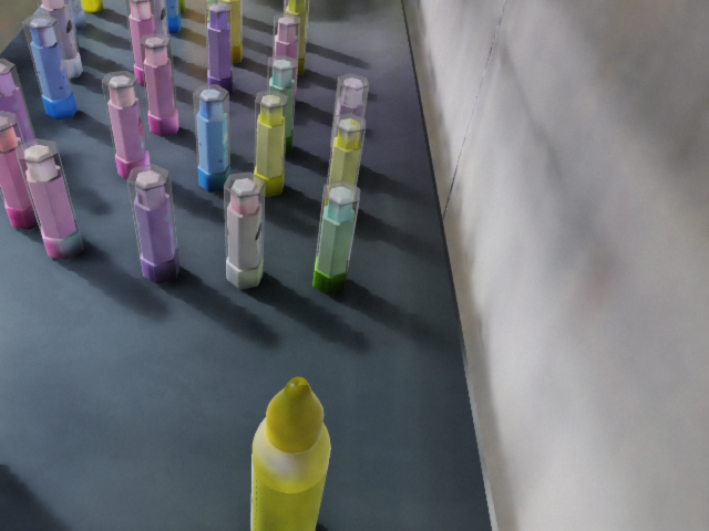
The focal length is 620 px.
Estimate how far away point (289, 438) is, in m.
0.205
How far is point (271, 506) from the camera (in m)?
0.234
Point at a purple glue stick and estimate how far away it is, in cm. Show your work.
Location: (143, 193)
Edges: (135, 226), (174, 221)
Size in pixels = sqrt((174 - 135)^2 + (226 - 221)^2) = 39 px
Physical size ≈ 2.2 cm
Distance from the camera = focal length * physical size / size in pixels = 620 * 2.2 / 39 = 35.0 cm
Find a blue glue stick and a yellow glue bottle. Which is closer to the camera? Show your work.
Blue glue stick: at (212, 124), depth ≈ 41.1 cm
Yellow glue bottle: at (296, 447), depth ≈ 21.0 cm
Comparison: 21.0 < 41.1
Closer to the camera: yellow glue bottle
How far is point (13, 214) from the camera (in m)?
0.393
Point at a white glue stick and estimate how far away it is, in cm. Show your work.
Location: (246, 189)
Edges: (225, 230), (263, 230)
Size in pixels = 263 - 225 = 38 px
Physical size ≈ 2.2 cm
Distance from the camera = focal length * physical size / size in pixels = 620 * 2.2 / 38 = 35.9 cm
